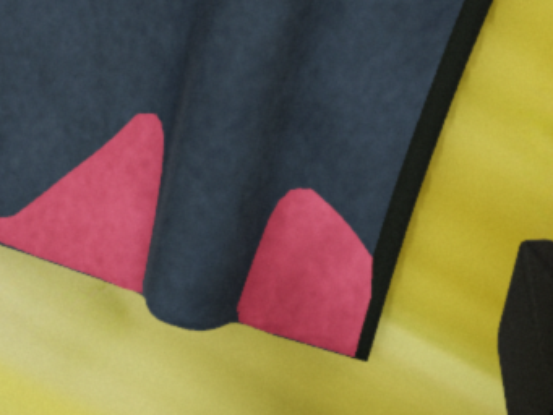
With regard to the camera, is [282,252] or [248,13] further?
[282,252]

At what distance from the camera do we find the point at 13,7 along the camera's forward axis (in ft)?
0.90

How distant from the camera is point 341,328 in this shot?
0.28 meters

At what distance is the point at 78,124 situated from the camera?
0.912ft

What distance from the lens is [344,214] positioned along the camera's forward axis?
272 mm

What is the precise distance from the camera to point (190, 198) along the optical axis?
25.7 centimetres

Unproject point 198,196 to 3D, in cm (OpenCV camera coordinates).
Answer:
(-1.9, -0.3, 25.7)

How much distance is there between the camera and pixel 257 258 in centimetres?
27.4

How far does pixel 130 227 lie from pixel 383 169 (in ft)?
0.23

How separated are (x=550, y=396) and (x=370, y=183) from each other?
18.2cm

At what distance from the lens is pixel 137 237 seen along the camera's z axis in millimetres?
276

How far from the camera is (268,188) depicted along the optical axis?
268mm

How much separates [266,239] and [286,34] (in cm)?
5.5

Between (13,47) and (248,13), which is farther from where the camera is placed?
(13,47)

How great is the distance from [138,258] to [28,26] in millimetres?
69

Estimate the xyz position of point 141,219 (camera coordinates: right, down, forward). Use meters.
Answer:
(-0.036, 0.003, 0.276)
